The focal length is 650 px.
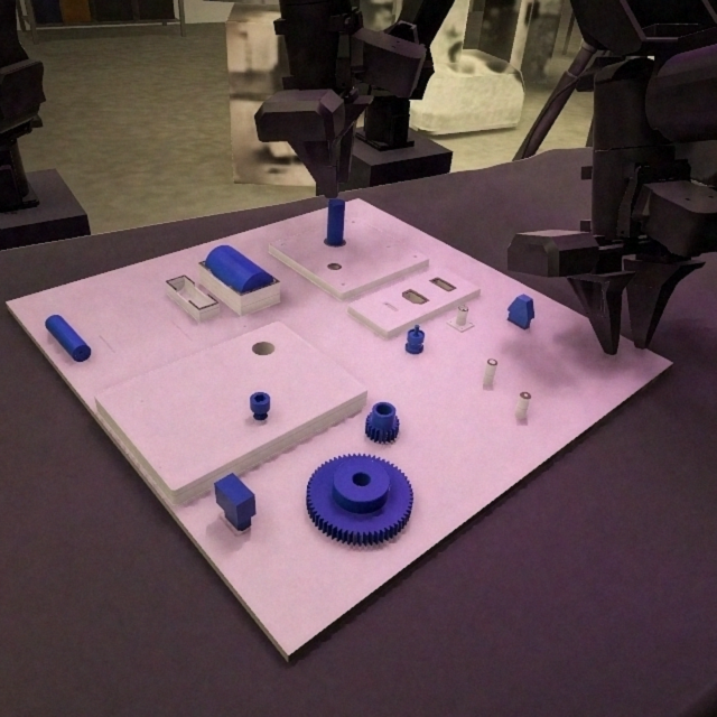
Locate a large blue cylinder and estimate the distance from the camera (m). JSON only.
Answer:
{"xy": [226, 255], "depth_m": 0.545}

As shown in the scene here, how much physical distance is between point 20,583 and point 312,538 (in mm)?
152

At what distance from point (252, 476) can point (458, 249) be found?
1.221ft

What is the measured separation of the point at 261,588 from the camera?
33.4 centimetres

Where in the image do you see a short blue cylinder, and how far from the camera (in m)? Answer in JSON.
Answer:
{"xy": [340, 205], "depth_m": 0.601}

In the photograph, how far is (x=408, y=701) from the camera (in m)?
0.300

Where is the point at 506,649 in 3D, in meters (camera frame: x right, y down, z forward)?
(0.074, 0.145, 0.324)

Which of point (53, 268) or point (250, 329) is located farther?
point (53, 268)

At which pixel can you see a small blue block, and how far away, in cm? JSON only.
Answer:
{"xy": [521, 318], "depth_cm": 54.3}

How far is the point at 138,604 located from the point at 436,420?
0.219 metres

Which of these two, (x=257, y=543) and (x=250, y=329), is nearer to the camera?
(x=257, y=543)

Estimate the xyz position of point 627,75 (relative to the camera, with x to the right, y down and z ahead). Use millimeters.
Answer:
(188, -197, 452)

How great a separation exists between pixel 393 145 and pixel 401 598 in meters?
0.694

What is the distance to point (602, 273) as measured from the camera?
0.473 m

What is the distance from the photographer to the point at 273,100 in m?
0.484

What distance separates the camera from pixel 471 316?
1.824 ft

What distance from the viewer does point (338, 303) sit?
1.833ft

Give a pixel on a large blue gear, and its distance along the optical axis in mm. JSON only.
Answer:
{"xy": [345, 492], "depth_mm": 363}

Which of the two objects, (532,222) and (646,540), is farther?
(532,222)

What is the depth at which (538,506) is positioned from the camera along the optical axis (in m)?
0.400

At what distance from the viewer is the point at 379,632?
32.6 centimetres
